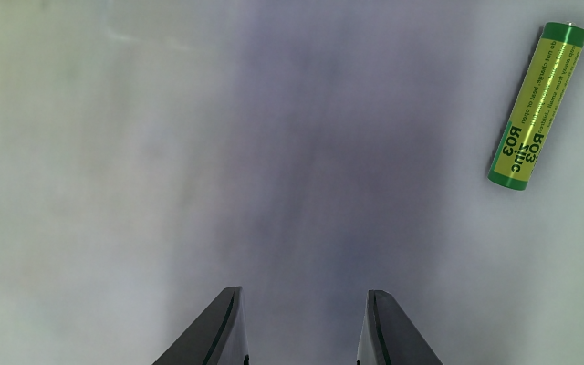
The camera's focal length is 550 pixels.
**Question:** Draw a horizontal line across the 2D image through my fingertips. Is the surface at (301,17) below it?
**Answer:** No.

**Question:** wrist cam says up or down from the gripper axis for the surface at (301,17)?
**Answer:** Up.

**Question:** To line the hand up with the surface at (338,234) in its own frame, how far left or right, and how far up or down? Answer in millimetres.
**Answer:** 9 millimeters right, 25 millimeters down.

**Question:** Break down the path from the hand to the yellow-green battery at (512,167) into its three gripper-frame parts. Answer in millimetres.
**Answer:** 53 millimeters right, 4 millimeters up, 53 millimeters forward.

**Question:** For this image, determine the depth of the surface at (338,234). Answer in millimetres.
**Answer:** 164 millimeters.

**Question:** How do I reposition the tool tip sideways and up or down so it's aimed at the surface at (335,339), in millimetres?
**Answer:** 10 millimeters right, 58 millimeters down.

